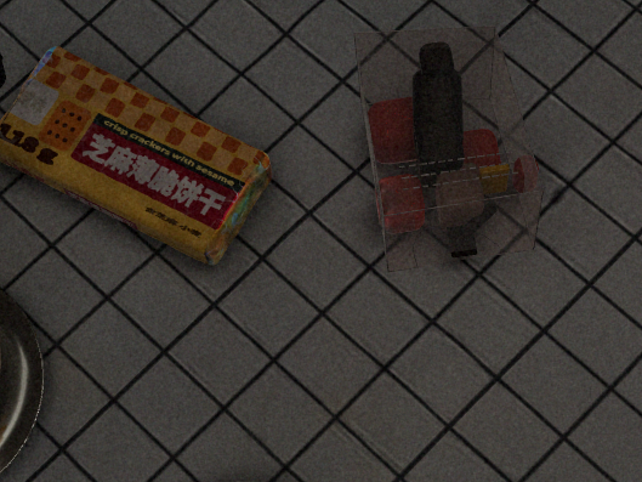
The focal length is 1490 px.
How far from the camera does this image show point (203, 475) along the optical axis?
0.81 meters

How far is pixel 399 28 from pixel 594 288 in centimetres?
19.9

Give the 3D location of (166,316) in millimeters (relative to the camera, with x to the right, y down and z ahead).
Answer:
(-87, 42, 840)

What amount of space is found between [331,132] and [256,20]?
0.292 ft

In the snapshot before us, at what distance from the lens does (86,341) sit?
32.95 inches

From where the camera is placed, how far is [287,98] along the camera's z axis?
0.89 meters

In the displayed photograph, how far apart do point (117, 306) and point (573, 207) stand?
0.871ft

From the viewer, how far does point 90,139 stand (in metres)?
0.86

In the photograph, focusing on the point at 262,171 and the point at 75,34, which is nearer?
the point at 262,171

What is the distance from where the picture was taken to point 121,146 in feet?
2.81

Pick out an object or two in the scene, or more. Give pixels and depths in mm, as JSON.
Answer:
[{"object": "yellow snack package", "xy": [155, 173], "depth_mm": 849}, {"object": "clear plastic box", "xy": [441, 128], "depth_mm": 784}]

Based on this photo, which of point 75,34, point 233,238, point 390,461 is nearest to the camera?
point 390,461

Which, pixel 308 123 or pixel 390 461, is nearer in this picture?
pixel 390 461

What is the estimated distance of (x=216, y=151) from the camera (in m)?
0.85

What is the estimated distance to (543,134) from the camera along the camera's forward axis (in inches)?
34.30

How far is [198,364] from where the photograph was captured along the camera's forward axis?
2.715 ft

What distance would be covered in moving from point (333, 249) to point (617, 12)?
0.23 m

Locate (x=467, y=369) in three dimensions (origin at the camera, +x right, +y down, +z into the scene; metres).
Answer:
(0.080, 0.070, 0.817)
